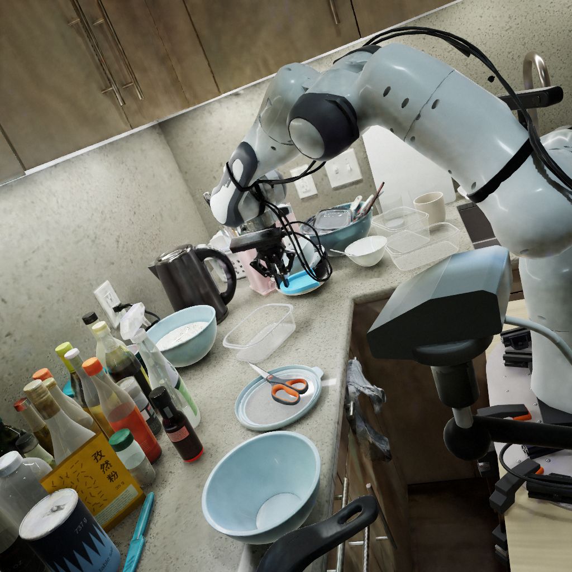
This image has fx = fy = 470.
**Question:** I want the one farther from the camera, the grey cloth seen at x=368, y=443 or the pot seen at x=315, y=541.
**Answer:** the grey cloth

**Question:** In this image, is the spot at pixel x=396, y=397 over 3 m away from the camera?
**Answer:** no

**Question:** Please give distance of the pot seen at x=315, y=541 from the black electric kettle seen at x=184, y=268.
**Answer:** 0.97 m

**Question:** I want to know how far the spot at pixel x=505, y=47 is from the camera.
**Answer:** 1.47 m

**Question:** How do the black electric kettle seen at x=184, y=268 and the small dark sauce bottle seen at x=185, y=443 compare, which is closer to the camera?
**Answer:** the small dark sauce bottle

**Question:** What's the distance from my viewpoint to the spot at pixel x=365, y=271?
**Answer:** 1.39 m

